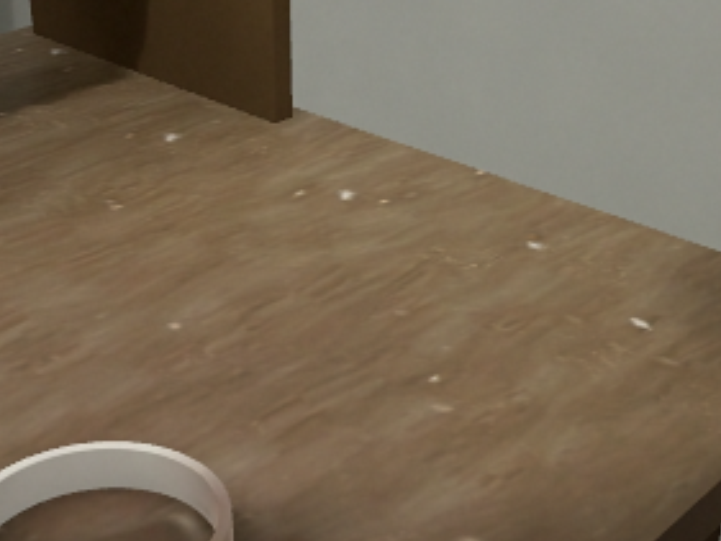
What's the distance from my viewpoint to the spot at <150, 70>? approx. 92.6 centimeters
distance camera the spot at <44, 19> approx. 98.6 centimeters
Check: the spot at <155, 60> nearer than 200 centimeters to camera? Return a boolean. true
Could you estimate how far the spot at <280, 91> is from the camera? approx. 85.5 centimeters
Give me the range from the camera to the spot at <98, 11>. approx. 94.2 centimeters
Looking at this photo, what's the depth of the spot at <127, 39>? approx. 93.1 centimeters
